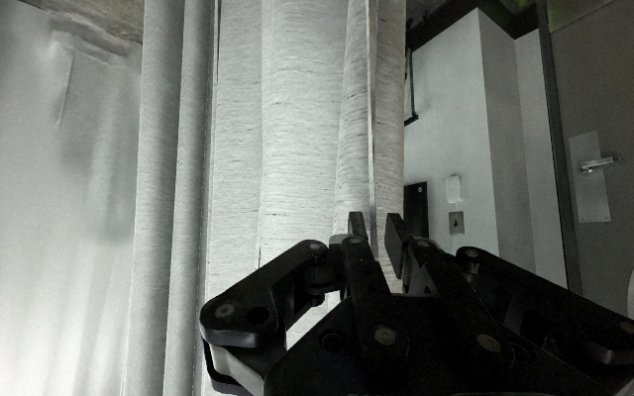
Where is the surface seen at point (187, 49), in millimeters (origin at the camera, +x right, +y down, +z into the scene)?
(-365, -421, 794)

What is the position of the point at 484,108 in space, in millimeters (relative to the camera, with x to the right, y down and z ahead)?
(770, -411, 1291)

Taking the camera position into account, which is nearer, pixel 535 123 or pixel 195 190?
pixel 195 190

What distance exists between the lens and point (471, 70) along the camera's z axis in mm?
1365

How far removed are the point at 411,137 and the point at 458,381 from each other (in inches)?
66.64

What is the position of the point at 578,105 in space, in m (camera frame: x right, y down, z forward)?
(1.213, -0.430, 1.307)

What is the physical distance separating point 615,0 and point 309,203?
1802mm

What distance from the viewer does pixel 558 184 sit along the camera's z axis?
4.378 ft

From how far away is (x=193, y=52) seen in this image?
799 millimetres

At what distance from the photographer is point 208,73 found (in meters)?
0.838

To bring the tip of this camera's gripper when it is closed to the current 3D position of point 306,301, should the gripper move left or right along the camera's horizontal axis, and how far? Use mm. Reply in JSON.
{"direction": "left", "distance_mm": 38}

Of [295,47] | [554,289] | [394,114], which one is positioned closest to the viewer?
[554,289]

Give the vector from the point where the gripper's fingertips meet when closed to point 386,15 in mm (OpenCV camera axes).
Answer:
(47, -229, 153)

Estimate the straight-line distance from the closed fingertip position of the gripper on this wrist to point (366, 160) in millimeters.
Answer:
52

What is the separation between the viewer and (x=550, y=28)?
4.696 ft

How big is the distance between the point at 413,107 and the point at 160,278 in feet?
4.765

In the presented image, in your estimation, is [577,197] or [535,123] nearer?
[577,197]

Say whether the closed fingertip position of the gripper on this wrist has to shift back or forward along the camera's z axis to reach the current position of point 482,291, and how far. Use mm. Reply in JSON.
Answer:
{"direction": "back", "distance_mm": 53}

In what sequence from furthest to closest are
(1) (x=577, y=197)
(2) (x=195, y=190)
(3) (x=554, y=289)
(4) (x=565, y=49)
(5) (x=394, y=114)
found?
(4) (x=565, y=49), (1) (x=577, y=197), (2) (x=195, y=190), (5) (x=394, y=114), (3) (x=554, y=289)

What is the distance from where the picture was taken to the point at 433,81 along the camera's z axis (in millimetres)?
1546

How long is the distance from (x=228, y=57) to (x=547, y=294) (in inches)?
24.19

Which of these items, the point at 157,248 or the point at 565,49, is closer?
the point at 157,248

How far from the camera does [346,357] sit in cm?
7.3

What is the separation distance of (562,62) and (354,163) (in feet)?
5.830

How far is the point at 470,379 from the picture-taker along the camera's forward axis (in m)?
0.067

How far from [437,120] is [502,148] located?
34.0 centimetres

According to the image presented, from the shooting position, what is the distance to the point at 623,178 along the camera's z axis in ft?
3.795
